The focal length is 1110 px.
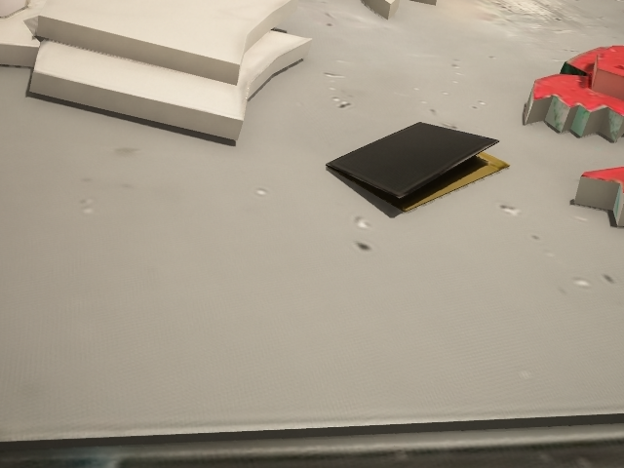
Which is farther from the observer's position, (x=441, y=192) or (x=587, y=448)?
(x=441, y=192)

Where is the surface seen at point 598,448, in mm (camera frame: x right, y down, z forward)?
(76, 57, 297)

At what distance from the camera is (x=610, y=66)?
1.643 ft

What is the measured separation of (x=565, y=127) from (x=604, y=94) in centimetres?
3.0

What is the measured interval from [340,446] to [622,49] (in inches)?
12.46

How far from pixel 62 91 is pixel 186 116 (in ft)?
0.17

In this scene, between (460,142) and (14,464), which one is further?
(460,142)

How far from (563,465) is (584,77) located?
0.890ft

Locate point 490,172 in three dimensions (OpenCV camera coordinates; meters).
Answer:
(0.070, -0.024, 0.435)

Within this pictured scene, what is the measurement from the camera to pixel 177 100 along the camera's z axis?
0.43 metres

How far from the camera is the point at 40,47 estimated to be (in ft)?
1.51

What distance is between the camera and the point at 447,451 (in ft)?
0.94

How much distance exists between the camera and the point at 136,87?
43.6 centimetres

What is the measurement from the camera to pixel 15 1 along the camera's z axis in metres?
0.49

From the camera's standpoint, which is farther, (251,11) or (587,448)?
(251,11)

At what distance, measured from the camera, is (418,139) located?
1.457ft

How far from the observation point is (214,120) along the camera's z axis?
424 mm
